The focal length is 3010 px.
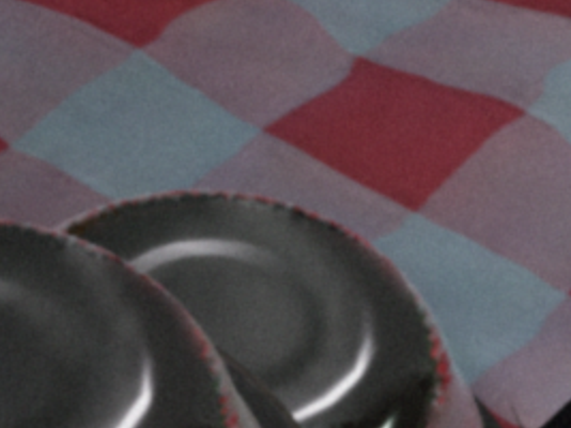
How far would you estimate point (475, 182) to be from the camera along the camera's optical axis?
663mm

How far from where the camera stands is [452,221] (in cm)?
65.3

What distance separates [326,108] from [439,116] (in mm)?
26

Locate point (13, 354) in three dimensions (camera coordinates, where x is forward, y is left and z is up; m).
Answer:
(0.490, 0.044, -0.023)

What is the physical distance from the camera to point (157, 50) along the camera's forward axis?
69.0cm

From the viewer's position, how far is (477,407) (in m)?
0.610

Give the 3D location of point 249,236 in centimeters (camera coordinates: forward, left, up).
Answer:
(58.0, 0.7, -0.4)

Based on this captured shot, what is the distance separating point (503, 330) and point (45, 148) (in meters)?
0.112

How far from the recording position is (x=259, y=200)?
1.937 feet

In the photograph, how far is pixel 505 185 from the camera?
663 mm

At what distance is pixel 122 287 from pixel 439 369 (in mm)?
87

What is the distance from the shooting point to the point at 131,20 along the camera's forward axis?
69.7cm

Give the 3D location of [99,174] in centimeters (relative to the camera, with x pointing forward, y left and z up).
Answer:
(65.7, 4.1, 0.9)

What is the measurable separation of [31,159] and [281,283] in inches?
4.23

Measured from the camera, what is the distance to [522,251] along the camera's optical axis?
2.124 feet

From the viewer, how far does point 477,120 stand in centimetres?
67.6
